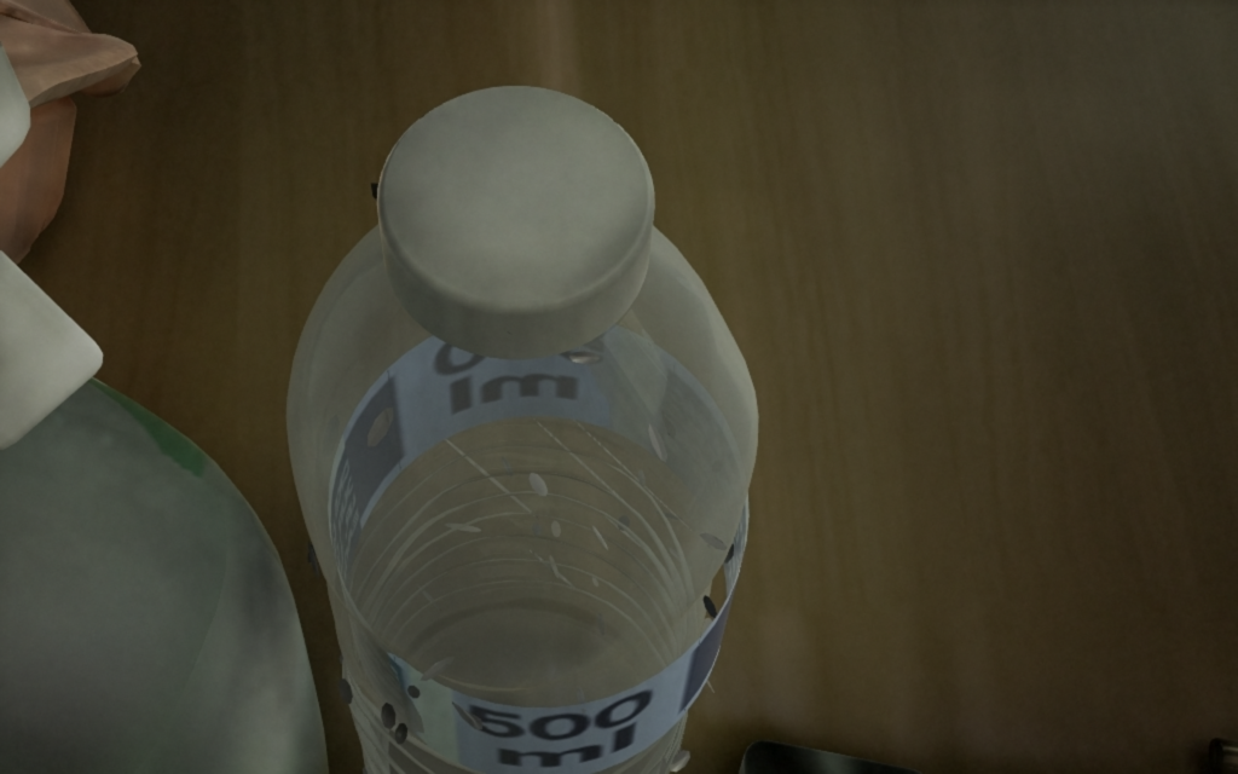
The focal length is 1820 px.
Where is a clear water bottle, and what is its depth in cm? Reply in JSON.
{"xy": [481, 435], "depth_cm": 21.3}
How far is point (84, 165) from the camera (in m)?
0.44
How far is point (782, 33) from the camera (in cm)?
47.0
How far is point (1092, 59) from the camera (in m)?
0.47
